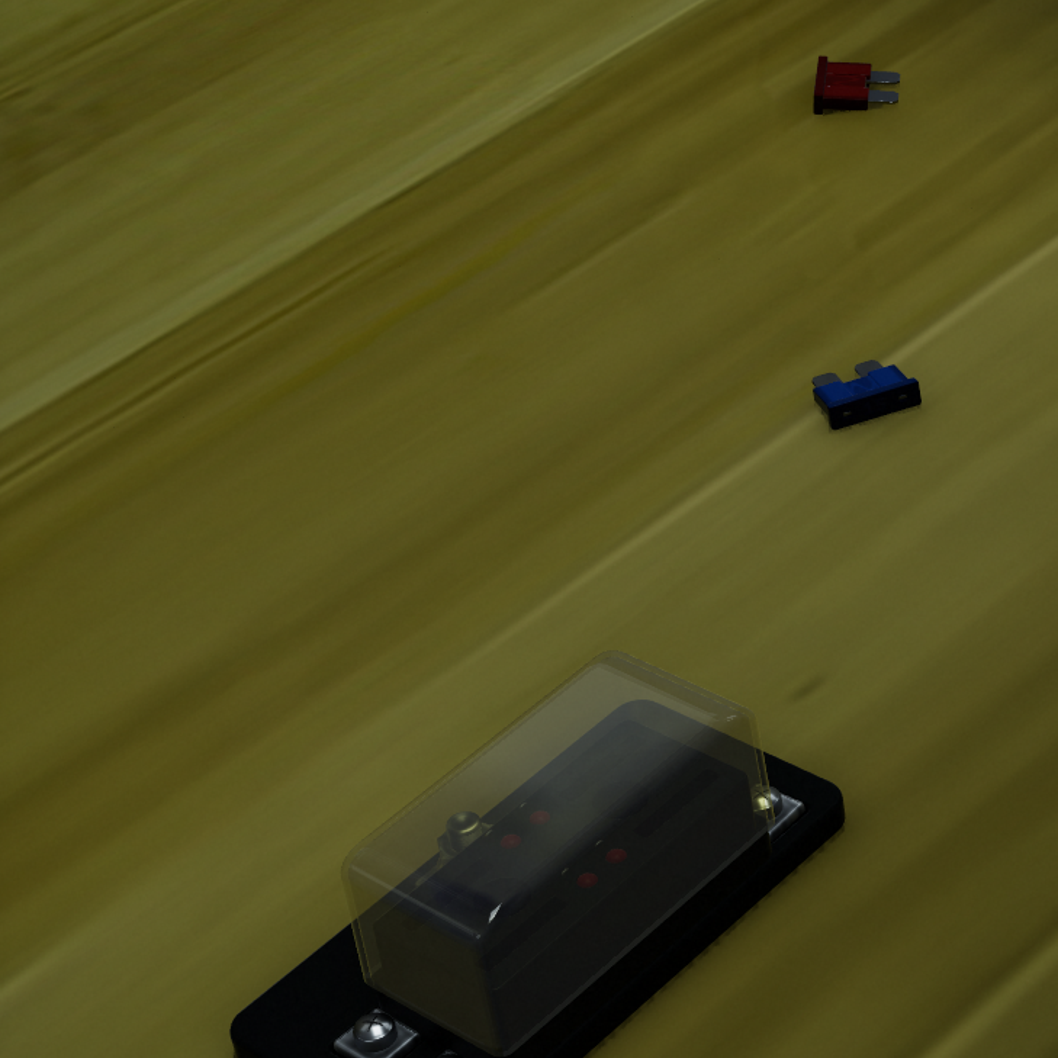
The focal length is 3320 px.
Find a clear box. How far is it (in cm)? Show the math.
Location: (684, 759)
Edge pixels: (383, 993), (724, 696)
Span in the image = sqrt((724 - 383)^2 + (993 - 696)^2) = 452 px
True span ≈ 7.2 cm
Depth = focal length * true span / span in the image = 3320 * 7.2 / 452 = 52.9 cm
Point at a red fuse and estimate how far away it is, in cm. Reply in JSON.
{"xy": [832, 84], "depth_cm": 77.1}
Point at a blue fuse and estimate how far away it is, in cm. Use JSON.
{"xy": [855, 399], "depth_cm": 65.9}
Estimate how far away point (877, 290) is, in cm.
70.2
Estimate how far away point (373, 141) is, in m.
0.78
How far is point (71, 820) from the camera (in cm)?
59.0
